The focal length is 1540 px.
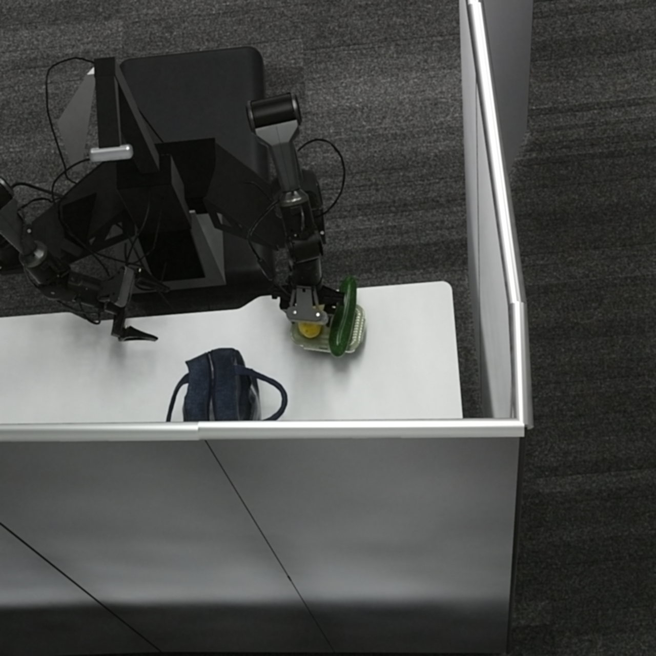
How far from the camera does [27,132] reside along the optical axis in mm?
4205

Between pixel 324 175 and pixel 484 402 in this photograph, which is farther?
pixel 324 175

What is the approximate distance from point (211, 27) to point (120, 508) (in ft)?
7.381

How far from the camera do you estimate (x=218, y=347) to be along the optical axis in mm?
3183

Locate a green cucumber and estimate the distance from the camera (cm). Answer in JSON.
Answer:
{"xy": [336, 343], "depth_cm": 304.6}

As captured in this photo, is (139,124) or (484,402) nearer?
(139,124)

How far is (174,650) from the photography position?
360.0cm

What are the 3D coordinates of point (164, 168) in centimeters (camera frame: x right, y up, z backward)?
(-34.3, 33.5, -323.7)

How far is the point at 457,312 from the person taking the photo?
390.3cm

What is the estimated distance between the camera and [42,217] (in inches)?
129.85

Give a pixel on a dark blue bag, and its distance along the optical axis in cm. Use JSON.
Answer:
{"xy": [213, 397], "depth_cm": 295.1}

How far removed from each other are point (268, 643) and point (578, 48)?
1791 mm

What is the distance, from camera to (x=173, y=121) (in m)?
3.991

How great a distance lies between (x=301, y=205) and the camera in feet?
9.371

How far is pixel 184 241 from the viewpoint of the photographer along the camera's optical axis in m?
3.465

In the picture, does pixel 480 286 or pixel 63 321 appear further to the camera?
pixel 63 321

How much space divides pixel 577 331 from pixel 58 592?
5.070 feet

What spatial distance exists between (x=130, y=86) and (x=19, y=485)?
6.719 feet

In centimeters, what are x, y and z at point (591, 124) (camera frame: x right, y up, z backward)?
(69.2, 53.5, -404.8)
